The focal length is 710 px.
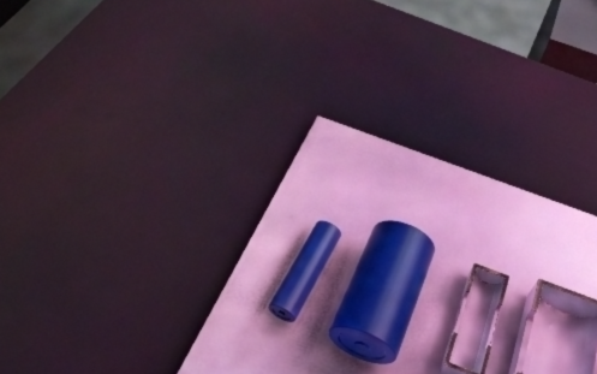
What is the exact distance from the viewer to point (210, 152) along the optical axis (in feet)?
1.324

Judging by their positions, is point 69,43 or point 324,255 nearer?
point 324,255

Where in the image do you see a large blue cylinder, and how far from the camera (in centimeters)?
(381, 263), 32.6 centimeters

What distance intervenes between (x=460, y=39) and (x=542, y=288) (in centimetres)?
19.3

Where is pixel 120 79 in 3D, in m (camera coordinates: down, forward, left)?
(-0.063, 0.429, 0.102)

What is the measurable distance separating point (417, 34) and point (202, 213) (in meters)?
0.187

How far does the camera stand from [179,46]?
44.5cm

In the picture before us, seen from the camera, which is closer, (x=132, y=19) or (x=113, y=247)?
(x=113, y=247)

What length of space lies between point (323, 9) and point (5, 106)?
0.197 metres

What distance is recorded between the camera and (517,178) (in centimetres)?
39.9

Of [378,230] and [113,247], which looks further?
[113,247]

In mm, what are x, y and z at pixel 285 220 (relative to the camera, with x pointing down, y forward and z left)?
(17, 374, 6)

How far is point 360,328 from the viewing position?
30.9cm

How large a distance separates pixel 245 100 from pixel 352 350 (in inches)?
6.53

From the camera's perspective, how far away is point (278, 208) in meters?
0.378

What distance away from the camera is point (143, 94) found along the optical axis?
42.4cm

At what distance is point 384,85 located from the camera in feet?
1.421

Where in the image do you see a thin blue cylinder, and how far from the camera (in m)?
(291, 301), 0.335 m

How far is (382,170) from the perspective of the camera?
1.286ft
